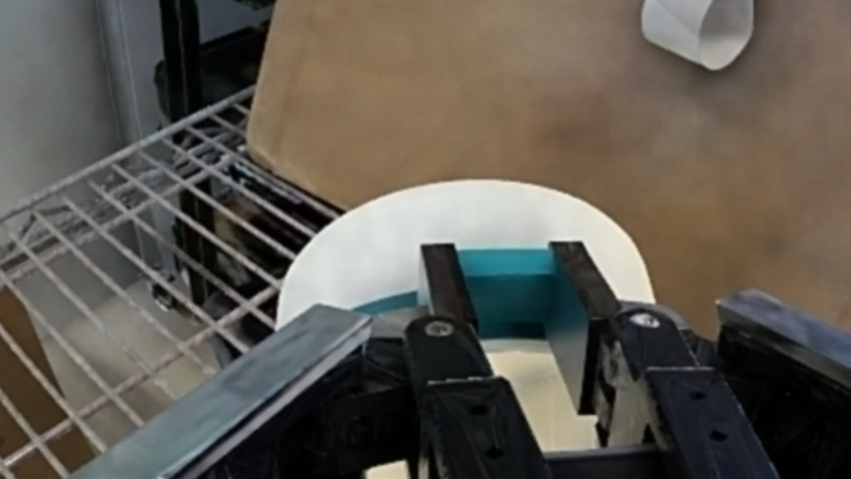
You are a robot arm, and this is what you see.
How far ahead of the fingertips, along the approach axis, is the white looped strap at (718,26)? 15 centimetres
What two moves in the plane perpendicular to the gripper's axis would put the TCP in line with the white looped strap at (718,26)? Right: 12 centimetres, then up: 5 centimetres
